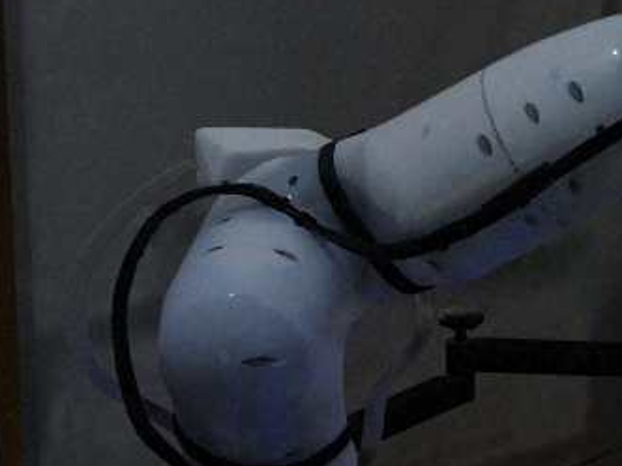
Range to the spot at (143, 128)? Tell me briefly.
Somewhere near 3.42 meters.
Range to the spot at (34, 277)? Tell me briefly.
Somewhere near 3.41 meters.
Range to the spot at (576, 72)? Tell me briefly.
Somewhere near 1.72 meters.
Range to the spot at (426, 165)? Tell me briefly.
Somewhere near 1.75 meters.
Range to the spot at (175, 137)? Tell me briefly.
Somewhere near 3.45 meters.
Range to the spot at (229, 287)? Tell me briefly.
Somewhere near 1.74 meters.
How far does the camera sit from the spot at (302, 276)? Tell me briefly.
Looks like 1.77 meters.
